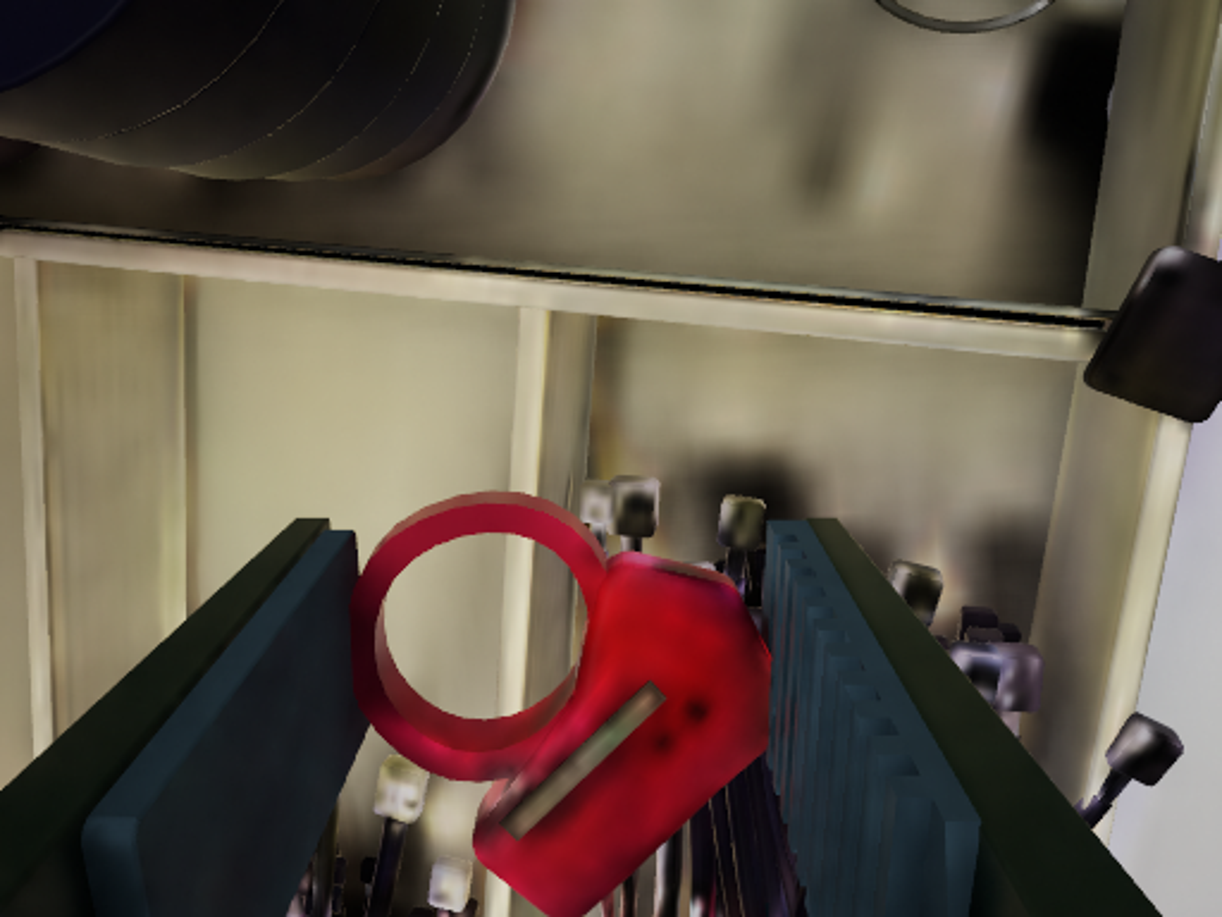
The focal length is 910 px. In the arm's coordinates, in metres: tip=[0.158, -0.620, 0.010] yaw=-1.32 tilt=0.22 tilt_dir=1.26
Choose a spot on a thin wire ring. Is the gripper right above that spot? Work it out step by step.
Thin wire ring: at (955, 29)
Spot straight below the gripper: (677, 461)
Error right in the picture ≈ 0.050 m
Error up in the picture ≈ 0.082 m
Picture right, in the arm's axes = (cos(yaw), sin(yaw)) = (cos(-1.32), sin(-1.32)) = (0.248, -0.969)
Picture up, in the arm's axes = (-sin(yaw), cos(yaw)) = (0.969, 0.248)
Move = error right × picture right + error up × picture up = 0.050 × (0.248, -0.969) + 0.082 × (0.969, 0.248) = (0.092, -0.028) m
New position = tip + move = (0.158, -0.620) + (0.092, -0.028) = (0.250, -0.648) m
Length of the move = √(0.092² + (-0.028)²) = 0.096 m
Lined up (within 0.02 m)? 0.096 ≥ 0.02, so no
